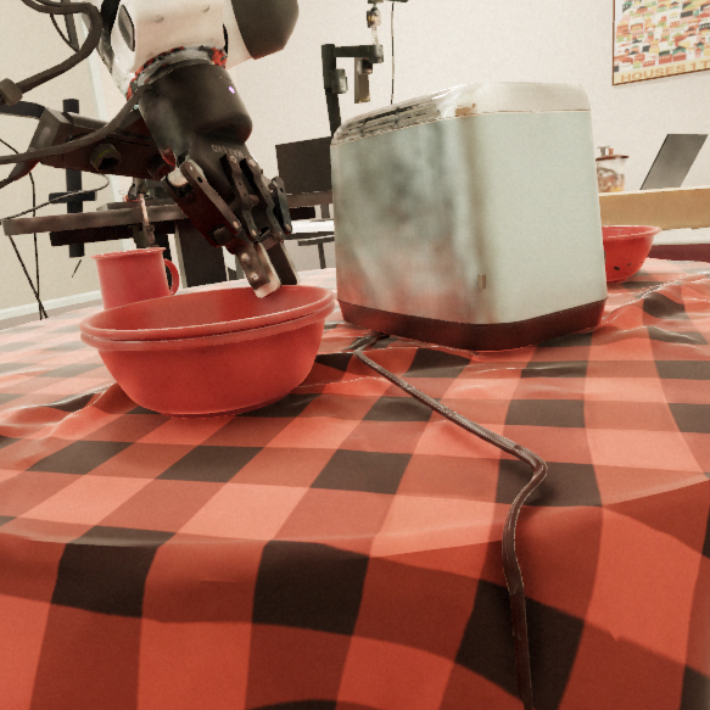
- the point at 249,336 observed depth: 32.3 cm
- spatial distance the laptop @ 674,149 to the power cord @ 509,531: 181.4 cm
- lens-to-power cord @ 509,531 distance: 21.1 cm
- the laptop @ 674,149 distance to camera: 168.1 cm
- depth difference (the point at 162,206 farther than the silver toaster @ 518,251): 59.7 cm
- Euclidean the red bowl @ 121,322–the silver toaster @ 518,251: 28.0 cm
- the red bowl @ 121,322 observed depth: 41.4 cm
